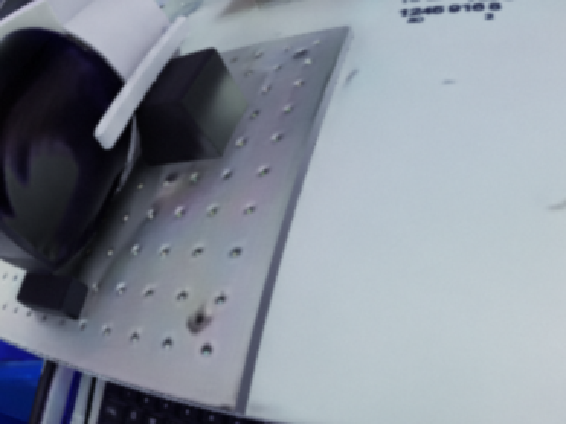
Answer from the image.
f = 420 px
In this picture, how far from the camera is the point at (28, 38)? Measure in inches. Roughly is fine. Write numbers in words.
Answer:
Eight inches.
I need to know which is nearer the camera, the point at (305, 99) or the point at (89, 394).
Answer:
The point at (305, 99).
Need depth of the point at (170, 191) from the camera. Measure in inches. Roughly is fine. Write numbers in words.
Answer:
Ten inches.
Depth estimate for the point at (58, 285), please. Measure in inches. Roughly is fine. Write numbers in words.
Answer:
Nine inches.
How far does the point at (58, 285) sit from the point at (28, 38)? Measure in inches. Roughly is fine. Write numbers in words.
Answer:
Six inches.
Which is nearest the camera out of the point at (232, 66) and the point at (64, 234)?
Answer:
The point at (64, 234).
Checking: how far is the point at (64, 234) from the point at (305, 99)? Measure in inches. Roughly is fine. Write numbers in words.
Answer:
Six inches.
